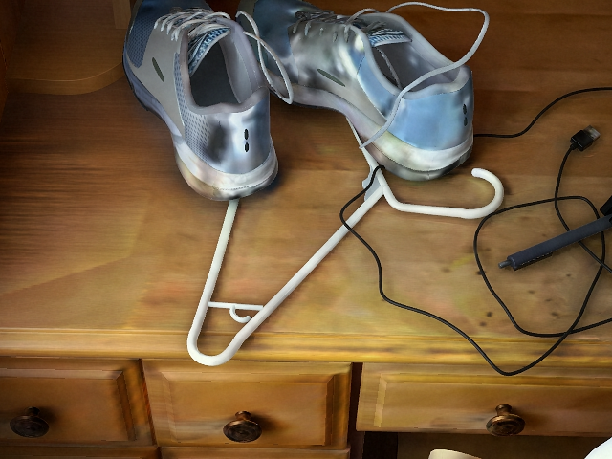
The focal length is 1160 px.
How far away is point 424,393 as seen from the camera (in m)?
0.977

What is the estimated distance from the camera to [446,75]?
1.014m

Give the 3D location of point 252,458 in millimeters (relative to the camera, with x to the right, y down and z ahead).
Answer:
(-50, 214, 1083)

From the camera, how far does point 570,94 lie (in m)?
1.100

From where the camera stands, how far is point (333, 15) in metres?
1.060

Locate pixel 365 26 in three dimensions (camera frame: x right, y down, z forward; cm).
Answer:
(5.3, -18.2, 103.7)

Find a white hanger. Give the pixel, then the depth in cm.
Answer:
[210, 280], 95.1 cm

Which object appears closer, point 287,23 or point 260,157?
point 260,157

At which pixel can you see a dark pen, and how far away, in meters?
(540, 251), 0.972 meters

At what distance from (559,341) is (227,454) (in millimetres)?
341

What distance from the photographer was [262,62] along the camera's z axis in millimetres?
987

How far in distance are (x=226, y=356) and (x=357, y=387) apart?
16.0 cm

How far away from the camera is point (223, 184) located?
985 millimetres

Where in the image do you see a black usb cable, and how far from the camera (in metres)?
[589, 137], 1.066 metres

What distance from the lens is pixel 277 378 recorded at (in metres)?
0.966

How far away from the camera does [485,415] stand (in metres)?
1.002

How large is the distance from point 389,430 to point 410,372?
0.096 m

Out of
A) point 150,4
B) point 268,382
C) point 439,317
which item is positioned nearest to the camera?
point 439,317

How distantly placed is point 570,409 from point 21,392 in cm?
46.9
